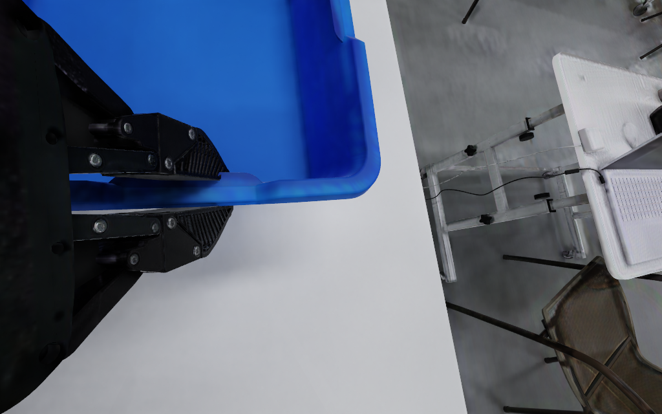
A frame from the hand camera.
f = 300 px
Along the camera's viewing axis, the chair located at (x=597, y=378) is 105.0 centimetres out.
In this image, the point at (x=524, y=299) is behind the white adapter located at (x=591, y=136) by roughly 81.9 centimetres.
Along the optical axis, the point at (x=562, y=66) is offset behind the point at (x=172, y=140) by 66.4 centimetres.
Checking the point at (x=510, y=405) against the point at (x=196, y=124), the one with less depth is the point at (x=196, y=124).
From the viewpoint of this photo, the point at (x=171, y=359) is 29.0 centimetres away.
